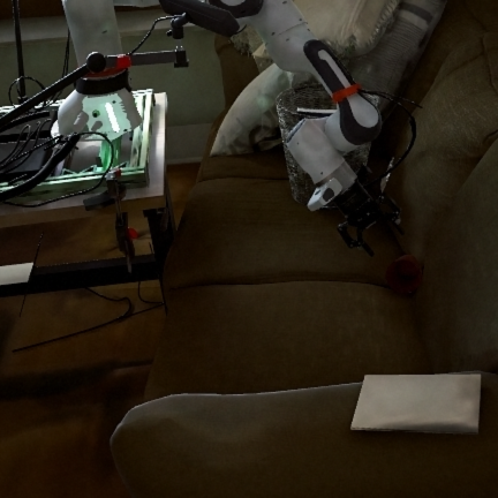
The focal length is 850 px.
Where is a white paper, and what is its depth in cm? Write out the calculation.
Location: (399, 394)
Opposite edges: (358, 400), (479, 404)
Size in pixels = √((479 − 358)² + (404 − 400)²) = 121 px
Actual size ≈ 17.8 cm
Distance from the camera = focal length × actual size ÷ size in pixels = 850 × 17.8 ÷ 121 = 125.0 cm
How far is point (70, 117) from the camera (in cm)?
205.0
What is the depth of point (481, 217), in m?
1.579
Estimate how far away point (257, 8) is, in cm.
191.5
